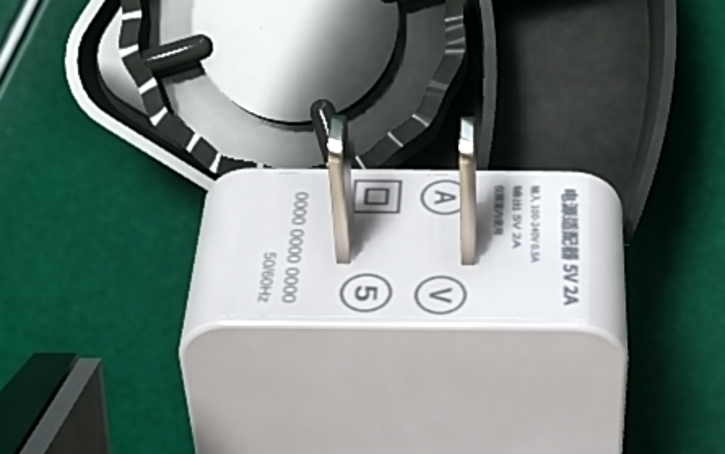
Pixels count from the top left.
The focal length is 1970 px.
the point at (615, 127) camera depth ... 23.2 cm
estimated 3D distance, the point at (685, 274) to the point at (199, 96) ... 6.5 cm
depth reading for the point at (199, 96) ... 22.9 cm
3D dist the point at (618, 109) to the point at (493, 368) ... 4.7 cm
